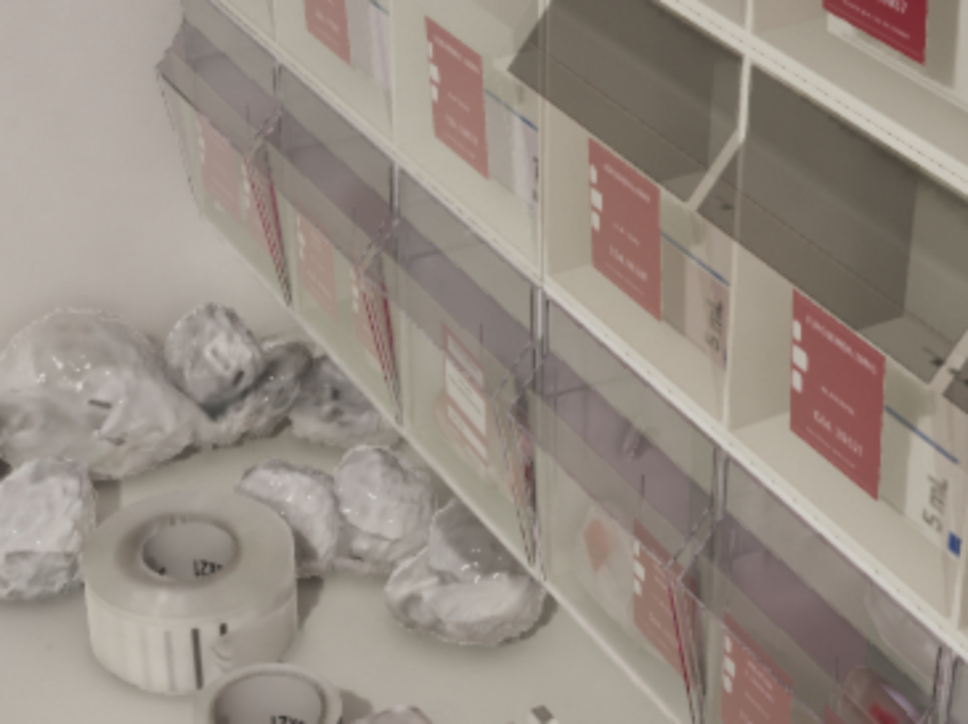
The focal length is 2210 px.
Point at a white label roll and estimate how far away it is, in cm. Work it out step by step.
Location: (184, 608)
Edge pixels: (85, 592), (297, 592)
Size in pixels = 297 - 85 = 212 px
Actual size ≈ 15.9 cm
Distance = focal length * actual size / size in pixels = 2210 * 15.9 / 212 = 165.8 cm
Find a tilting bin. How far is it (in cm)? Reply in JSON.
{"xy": [348, 205], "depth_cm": 160.9}
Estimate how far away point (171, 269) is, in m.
2.02
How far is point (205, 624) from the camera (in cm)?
162.8
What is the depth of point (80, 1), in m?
1.86
